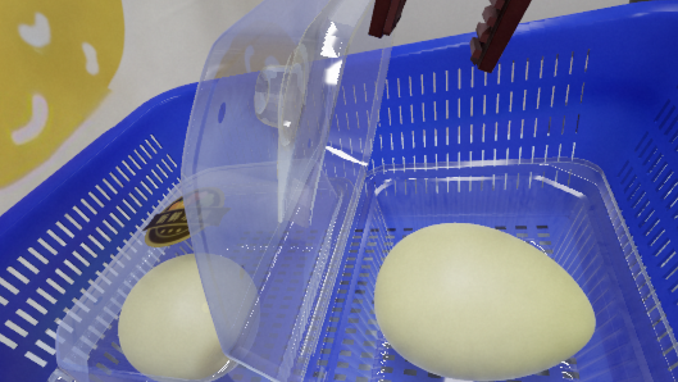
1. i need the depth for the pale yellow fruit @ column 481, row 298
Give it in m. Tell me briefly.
0.142m.
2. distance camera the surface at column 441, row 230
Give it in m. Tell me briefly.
Depth: 0.171m.
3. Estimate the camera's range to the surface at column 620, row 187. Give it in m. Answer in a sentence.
Its depth is about 0.229m.
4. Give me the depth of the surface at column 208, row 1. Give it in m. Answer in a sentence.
The camera is 0.468m from the surface at column 208, row 1.
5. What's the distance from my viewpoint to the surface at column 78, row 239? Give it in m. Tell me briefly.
0.216m or so.
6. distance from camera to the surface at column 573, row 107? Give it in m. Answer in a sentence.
Its depth is about 0.248m.
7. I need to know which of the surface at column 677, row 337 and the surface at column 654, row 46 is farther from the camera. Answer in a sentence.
The surface at column 654, row 46 sits farther back.
